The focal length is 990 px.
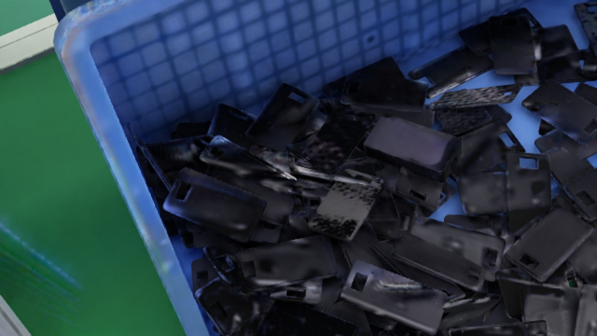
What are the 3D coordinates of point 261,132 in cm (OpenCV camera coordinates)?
(-2.8, -2.8, 76.5)

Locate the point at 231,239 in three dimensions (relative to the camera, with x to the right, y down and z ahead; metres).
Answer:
(-0.048, 0.051, 0.715)

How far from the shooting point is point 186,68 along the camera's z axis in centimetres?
74.9

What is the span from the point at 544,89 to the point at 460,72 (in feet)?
0.24

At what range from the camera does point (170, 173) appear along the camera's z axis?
748 millimetres

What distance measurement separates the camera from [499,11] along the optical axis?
0.87 m

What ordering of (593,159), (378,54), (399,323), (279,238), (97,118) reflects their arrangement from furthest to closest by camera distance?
1. (378,54)
2. (593,159)
3. (279,238)
4. (399,323)
5. (97,118)

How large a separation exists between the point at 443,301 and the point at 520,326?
63 millimetres

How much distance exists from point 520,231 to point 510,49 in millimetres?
175

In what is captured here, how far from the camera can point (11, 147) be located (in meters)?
0.88

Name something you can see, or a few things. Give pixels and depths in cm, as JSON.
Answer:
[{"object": "housing cover", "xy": [305, 263], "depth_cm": 68.5}]

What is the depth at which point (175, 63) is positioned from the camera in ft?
2.43

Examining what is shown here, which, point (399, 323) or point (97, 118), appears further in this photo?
point (399, 323)

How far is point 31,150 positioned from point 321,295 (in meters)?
0.33

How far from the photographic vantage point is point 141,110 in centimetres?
75.7

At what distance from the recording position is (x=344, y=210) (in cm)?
70.3

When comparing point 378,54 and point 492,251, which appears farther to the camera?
point 378,54

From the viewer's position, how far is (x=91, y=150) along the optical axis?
872 mm
